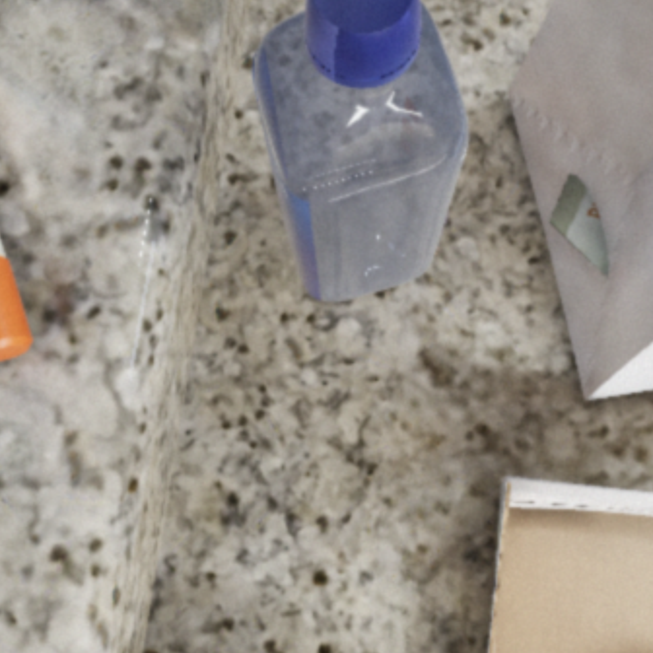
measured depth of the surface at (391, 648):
0.350 meters
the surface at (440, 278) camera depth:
0.382 meters
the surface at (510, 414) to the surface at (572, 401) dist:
0.028 meters
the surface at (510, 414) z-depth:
0.368 meters
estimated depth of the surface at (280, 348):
0.378 meters
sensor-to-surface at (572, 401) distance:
0.369 meters
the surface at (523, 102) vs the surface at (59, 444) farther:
the surface at (523, 102)
